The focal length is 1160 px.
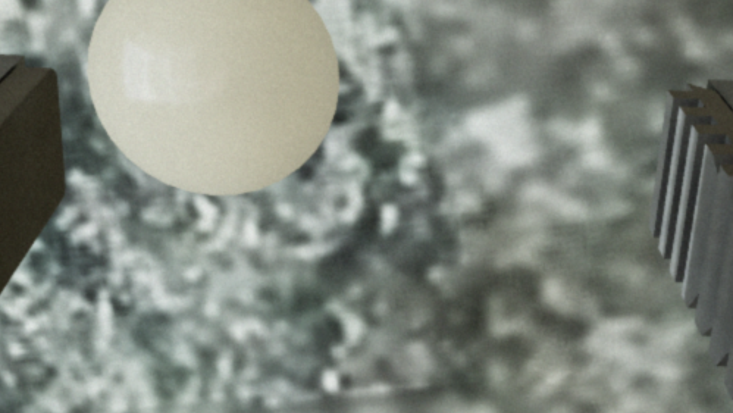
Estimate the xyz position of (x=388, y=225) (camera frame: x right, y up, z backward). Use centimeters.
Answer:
(0.3, -0.2, -14.4)

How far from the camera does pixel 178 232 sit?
0.146 metres

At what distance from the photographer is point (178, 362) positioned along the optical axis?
15.3 cm

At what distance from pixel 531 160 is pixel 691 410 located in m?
0.042

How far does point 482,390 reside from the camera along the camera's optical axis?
0.504ft

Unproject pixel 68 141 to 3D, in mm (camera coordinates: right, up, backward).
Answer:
(-36, 8, -141)

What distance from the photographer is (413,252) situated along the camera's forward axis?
146mm

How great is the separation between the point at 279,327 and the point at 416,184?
0.027 m

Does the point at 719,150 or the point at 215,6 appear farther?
the point at 215,6

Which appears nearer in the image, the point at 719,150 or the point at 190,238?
the point at 719,150

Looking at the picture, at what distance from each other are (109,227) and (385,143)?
37 mm

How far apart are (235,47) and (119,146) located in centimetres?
2.2

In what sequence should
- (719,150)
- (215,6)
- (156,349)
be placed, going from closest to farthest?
(719,150) < (215,6) < (156,349)

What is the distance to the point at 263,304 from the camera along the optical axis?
0.490 feet

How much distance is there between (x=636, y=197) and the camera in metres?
0.142

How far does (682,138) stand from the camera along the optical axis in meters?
0.088

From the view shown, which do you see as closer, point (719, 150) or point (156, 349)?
point (719, 150)

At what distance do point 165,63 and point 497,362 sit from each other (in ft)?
0.191

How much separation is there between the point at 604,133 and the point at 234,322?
0.173 feet

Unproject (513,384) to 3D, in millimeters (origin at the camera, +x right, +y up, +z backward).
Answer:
(19, -23, -153)

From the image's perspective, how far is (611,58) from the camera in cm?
13.5

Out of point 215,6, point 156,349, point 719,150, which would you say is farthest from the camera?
point 156,349

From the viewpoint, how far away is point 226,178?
0.453 feet
